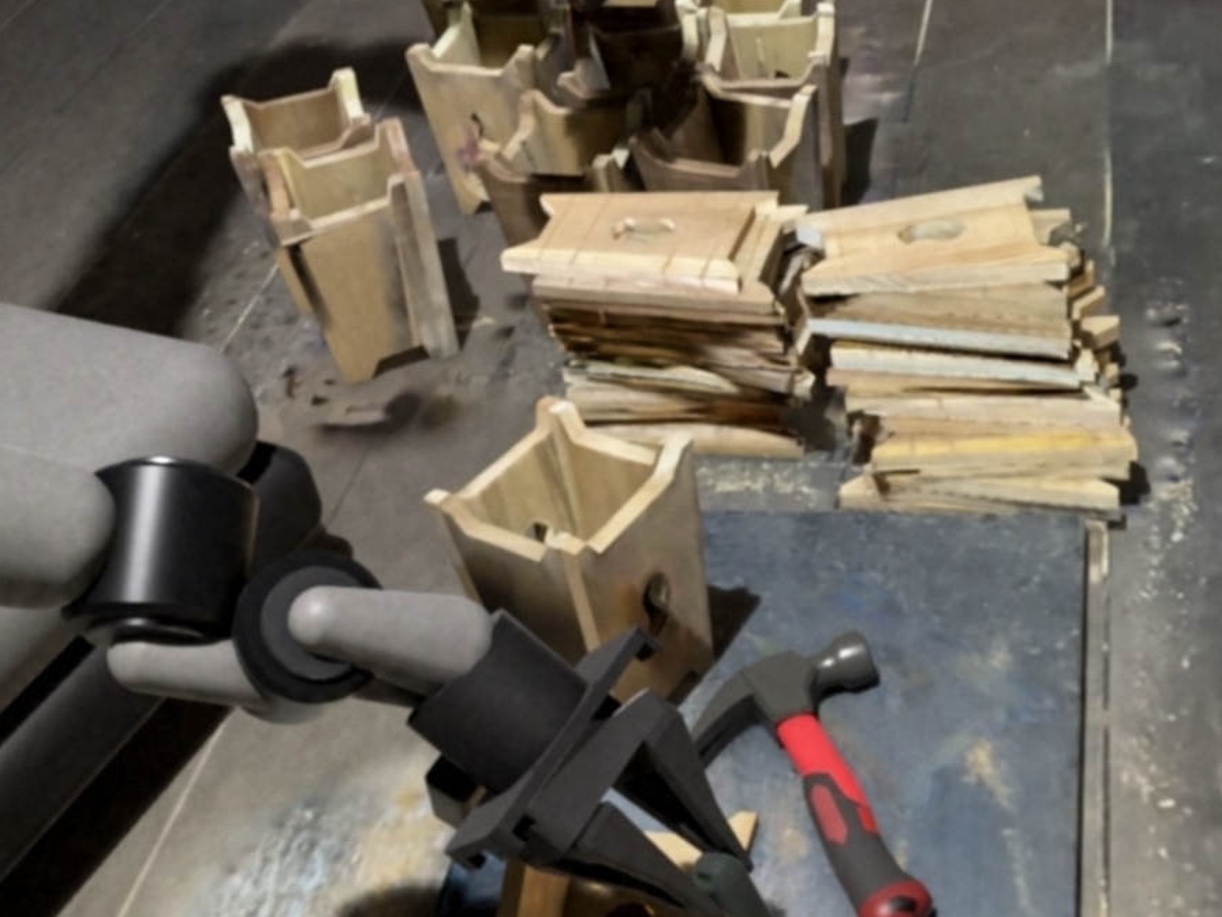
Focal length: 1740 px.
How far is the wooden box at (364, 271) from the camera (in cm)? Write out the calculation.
Actual size ≈ 15.2 cm
Endpoints: (335, 152), (386, 356)
Size in the image = √((386 − 335)² + (356 − 152)²) = 210 px
Distance from the camera = focal length × actual size / size in the image = 1740 × 15.2 / 210 = 125.9 cm
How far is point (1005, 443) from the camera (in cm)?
105.9
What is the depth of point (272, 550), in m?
1.016
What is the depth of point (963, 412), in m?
1.066
